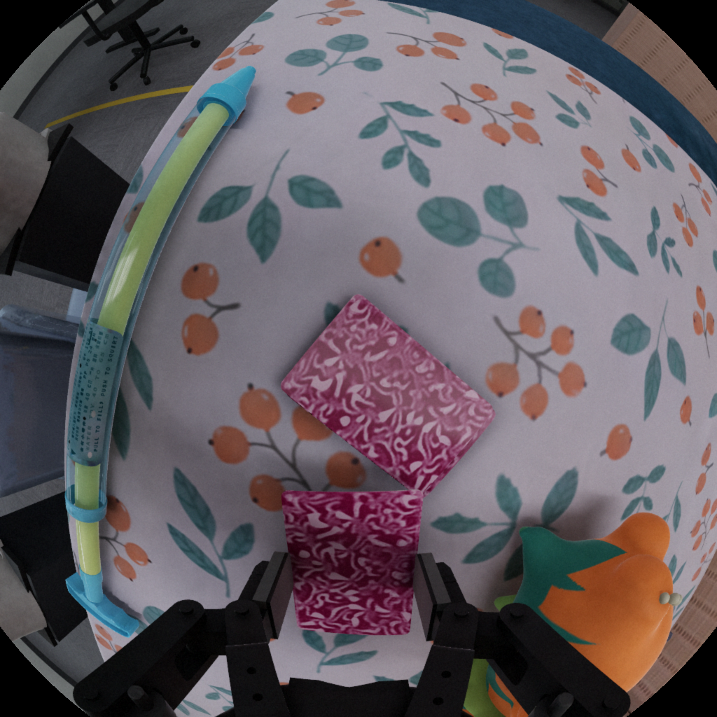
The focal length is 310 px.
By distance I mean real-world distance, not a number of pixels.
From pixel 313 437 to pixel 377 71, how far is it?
0.250 m

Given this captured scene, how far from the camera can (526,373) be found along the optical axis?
14.8 centimetres

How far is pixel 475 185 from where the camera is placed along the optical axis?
0.151 meters

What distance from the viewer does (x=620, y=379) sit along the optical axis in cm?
14.8

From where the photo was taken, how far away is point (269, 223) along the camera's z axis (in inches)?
5.91

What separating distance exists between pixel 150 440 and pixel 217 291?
95 millimetres

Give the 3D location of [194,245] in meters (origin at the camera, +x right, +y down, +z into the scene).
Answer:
(-0.093, -0.064, 0.150)

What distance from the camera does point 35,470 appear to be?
0.726 feet

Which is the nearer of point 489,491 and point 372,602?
point 372,602

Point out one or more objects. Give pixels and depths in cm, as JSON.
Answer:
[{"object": "pink patterned card", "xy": [335, 590], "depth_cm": 11.5}]

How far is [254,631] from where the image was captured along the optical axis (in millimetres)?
63

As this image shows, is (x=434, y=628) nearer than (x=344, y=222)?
Yes

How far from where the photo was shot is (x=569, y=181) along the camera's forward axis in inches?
5.97

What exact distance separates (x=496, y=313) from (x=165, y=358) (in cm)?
18.0

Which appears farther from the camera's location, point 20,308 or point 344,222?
point 20,308

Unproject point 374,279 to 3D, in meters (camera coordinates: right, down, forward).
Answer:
(0.008, -0.039, 0.149)

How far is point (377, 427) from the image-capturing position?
142 millimetres

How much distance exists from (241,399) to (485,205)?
0.557ft
